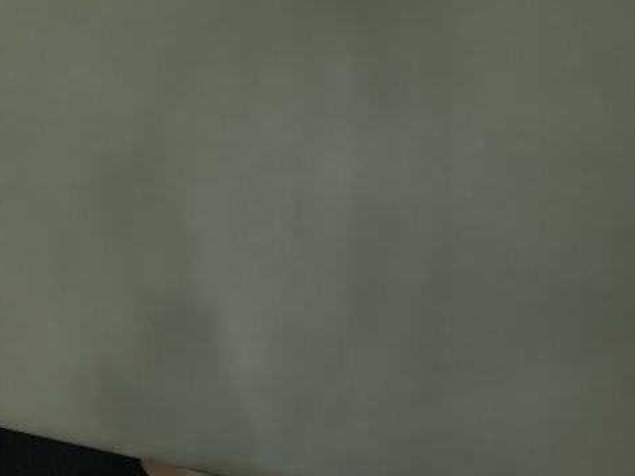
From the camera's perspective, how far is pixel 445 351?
81 mm

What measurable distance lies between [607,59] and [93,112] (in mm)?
34

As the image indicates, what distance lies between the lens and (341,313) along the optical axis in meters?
0.084

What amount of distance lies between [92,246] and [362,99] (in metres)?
0.023

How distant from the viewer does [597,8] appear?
0.074m

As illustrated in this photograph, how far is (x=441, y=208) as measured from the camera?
0.080m

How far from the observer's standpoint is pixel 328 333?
8.4 cm

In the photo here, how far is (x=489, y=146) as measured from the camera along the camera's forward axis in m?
0.078

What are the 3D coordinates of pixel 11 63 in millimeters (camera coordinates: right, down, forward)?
(-21, -12, 94)

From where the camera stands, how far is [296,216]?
0.277 ft

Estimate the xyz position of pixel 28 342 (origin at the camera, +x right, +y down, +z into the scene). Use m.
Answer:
(-0.020, 0.007, 0.097)

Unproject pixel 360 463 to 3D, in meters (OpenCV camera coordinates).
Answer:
(0.003, 0.014, 0.085)

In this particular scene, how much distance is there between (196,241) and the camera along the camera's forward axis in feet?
0.289

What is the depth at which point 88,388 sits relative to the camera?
0.095m

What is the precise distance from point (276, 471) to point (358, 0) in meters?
0.030
